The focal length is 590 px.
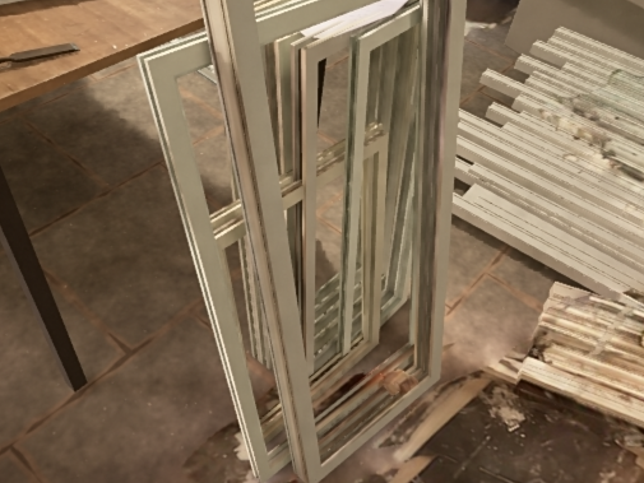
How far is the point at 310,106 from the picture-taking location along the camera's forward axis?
3.382 feet

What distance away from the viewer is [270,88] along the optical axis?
1054 mm

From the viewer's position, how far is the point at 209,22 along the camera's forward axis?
0.80 meters

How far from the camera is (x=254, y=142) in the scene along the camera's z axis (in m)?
0.86

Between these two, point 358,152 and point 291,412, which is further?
point 291,412

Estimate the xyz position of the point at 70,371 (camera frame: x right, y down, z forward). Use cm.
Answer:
(-64.1, 33.3, 147.7)

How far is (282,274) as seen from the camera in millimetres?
1024

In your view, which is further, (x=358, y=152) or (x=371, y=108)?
(x=371, y=108)

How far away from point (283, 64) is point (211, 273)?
379 mm

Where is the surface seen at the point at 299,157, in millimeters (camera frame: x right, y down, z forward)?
(-44, -159, 1122)

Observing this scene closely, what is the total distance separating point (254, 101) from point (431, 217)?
0.63 m

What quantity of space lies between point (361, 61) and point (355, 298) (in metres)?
0.91

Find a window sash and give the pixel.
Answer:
(191, 194)

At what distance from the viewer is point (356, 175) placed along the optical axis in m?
1.23

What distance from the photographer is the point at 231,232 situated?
1.05 metres

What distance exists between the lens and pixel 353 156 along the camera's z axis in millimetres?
1182

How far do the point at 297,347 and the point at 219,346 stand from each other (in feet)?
0.50

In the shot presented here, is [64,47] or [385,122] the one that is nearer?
[64,47]
